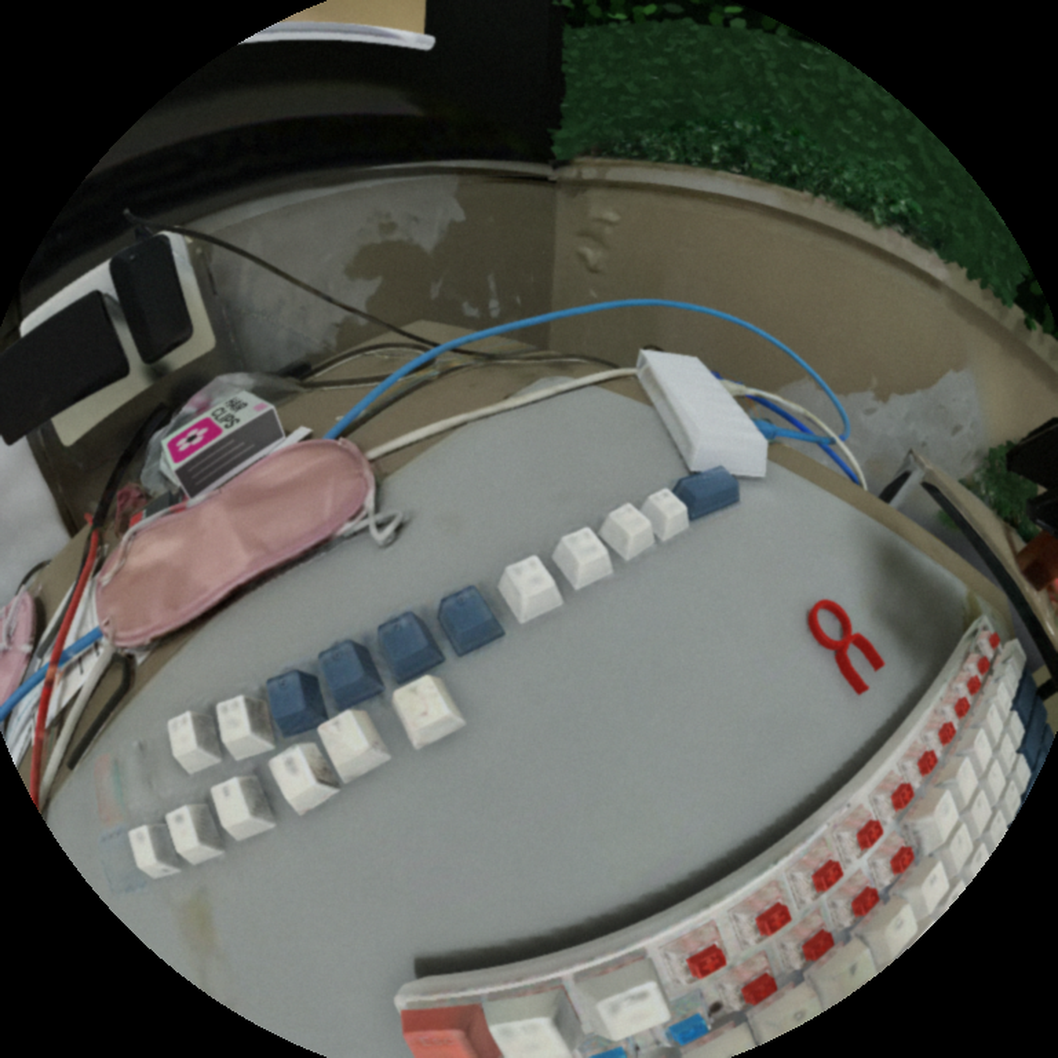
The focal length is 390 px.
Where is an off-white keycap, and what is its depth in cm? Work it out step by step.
Location: (626, 536)
Endpoints: (610, 513), (644, 548)
Size in pixels = √((644 − 610)² + (548 − 513)²) = 49 px
Real size ≈ 2.0 cm
Depth = focal length × real size / size in pixels = 390 × 2.0 / 49 = 15.9 cm
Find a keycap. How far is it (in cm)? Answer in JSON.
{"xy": [199, 739], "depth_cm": 8.2}
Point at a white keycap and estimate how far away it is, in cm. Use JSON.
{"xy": [357, 747], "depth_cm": 9.2}
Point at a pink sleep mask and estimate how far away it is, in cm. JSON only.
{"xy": [274, 533], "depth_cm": 14.2}
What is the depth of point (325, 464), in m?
0.17
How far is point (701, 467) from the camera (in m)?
0.19
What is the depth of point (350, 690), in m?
0.10
